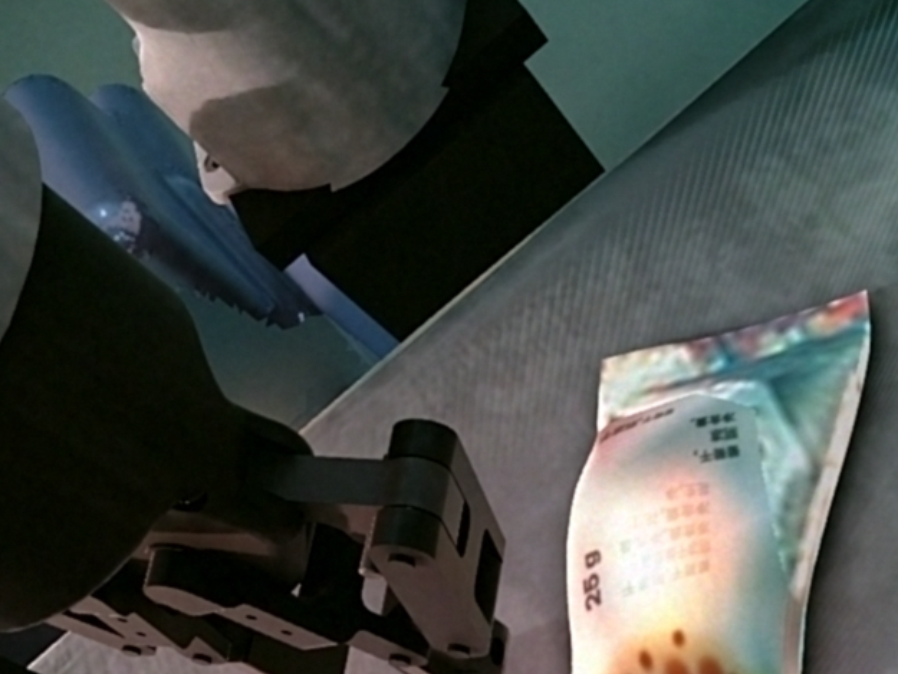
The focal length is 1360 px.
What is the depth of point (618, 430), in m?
0.53
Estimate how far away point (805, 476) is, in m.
0.47
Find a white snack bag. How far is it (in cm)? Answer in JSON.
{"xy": [663, 486], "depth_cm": 49.4}
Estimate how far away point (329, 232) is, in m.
0.69
